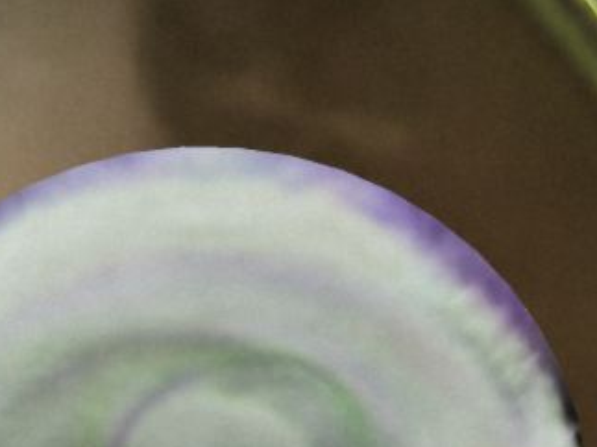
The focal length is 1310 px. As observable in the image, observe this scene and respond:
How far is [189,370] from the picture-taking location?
0.466ft

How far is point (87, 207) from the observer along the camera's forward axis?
13.8 centimetres

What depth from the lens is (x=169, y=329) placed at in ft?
0.458

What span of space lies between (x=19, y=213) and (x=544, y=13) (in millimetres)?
121

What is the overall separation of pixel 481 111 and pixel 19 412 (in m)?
0.119

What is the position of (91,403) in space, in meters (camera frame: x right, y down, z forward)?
(-0.023, 0.020, 0.142)

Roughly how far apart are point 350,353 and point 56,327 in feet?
0.104

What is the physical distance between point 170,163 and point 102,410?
28 mm

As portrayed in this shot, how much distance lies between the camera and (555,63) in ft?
0.762

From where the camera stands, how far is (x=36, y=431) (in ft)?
0.466

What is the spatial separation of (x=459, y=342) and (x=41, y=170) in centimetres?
11.2

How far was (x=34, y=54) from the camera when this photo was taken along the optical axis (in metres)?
0.226

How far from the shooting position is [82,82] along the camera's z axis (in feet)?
0.748

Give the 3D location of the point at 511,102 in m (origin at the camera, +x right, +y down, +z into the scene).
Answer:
(0.037, -0.021, 0.233)

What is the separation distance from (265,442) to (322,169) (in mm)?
31

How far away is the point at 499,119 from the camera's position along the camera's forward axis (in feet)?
0.767

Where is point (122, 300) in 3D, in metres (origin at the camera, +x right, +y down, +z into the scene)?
(-0.019, 0.008, 0.138)

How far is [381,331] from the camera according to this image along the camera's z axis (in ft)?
0.459
